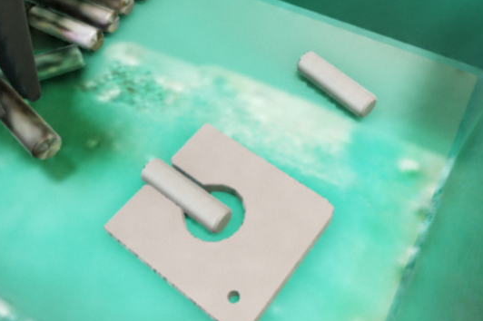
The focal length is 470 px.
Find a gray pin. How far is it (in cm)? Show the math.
Pixel: (216, 214)
Endpoints: (144, 166), (227, 224)
Apparent size = sqrt((227 - 144)**2 + (224 - 166)**2) = 101 px
Real size ~ 3.4 cm
Distance from the camera = focal length * real size / apparent size = 470 * 3.4 / 101 = 15.8 cm
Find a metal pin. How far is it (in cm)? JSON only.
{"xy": [66, 60], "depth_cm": 18.4}
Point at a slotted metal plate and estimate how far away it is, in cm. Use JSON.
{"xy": [259, 240], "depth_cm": 14.6}
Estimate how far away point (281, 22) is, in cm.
20.5
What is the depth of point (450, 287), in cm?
9.6
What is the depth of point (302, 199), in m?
0.153
